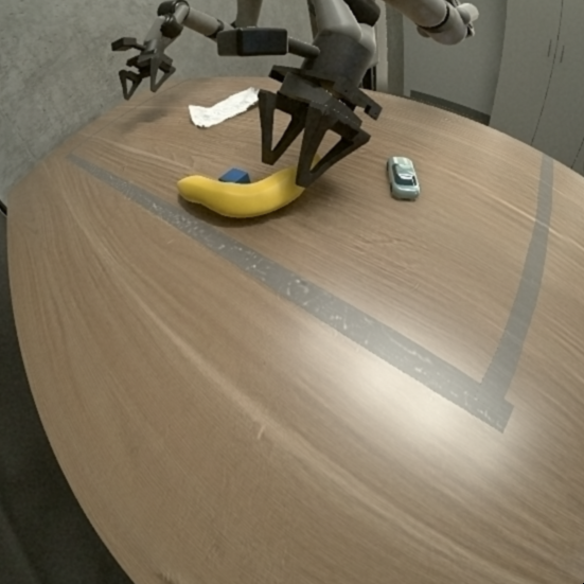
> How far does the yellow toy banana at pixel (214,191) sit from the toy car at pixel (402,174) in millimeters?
About 197 mm.
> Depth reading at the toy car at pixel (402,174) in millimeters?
About 277 mm.
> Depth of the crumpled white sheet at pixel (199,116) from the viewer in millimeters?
About 493 mm.
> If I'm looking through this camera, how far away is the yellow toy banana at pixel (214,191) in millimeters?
About 275 mm.
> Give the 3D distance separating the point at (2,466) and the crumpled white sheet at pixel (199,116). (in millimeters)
About 622 mm.
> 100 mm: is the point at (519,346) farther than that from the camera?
Yes.
